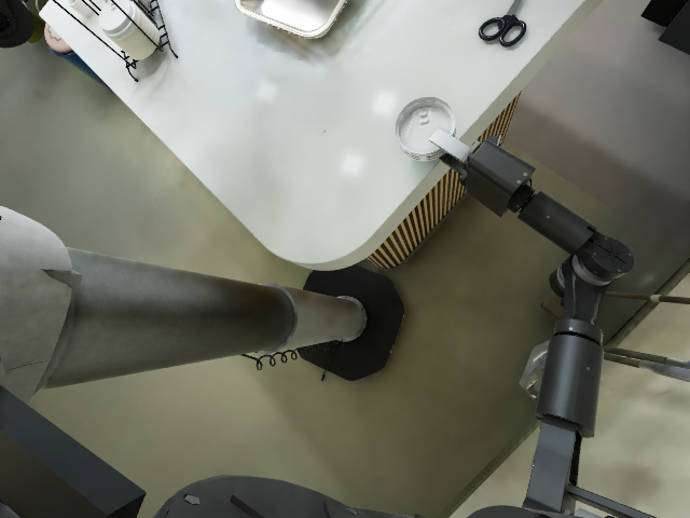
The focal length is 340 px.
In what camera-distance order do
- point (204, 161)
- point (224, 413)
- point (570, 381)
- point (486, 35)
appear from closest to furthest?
point (570, 381), point (486, 35), point (204, 161), point (224, 413)

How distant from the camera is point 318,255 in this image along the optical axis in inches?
25.11

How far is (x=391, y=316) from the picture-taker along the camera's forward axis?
1574mm

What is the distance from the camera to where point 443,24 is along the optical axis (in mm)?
649

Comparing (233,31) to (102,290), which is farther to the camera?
(233,31)

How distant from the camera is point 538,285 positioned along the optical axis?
147.1cm

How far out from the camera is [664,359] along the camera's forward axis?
31.16 inches

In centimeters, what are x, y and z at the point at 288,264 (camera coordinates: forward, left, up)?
(179.2, 29.5, -3.1)

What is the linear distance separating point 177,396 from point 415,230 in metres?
1.53

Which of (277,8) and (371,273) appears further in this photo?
(371,273)

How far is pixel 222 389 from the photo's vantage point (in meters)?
1.77

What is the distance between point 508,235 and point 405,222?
0.66 meters

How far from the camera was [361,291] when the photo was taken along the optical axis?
1.63 meters

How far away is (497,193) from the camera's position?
48.1 cm

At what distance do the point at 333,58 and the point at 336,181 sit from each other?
266 millimetres

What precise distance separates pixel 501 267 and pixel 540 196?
113.2cm

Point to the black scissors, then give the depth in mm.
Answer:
(504,23), 610 mm

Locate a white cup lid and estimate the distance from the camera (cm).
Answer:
[427, 116], 55.6 cm

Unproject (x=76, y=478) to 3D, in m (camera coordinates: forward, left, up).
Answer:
(0.138, 0.108, -0.088)
